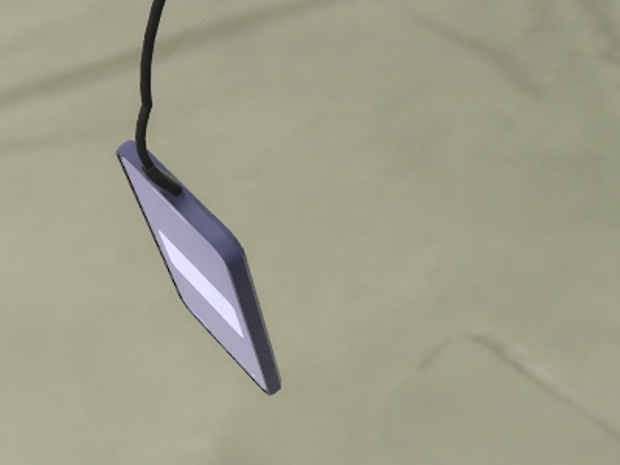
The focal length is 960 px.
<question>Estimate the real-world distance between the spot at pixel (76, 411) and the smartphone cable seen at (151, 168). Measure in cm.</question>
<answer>30.1</answer>
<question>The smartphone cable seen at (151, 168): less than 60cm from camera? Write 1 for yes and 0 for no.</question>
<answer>1</answer>
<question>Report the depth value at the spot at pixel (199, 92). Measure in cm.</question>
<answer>80.1</answer>
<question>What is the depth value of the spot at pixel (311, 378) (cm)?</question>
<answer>65.7</answer>
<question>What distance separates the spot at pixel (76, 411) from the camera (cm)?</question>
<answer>63.1</answer>
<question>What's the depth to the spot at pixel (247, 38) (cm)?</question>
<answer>84.1</answer>
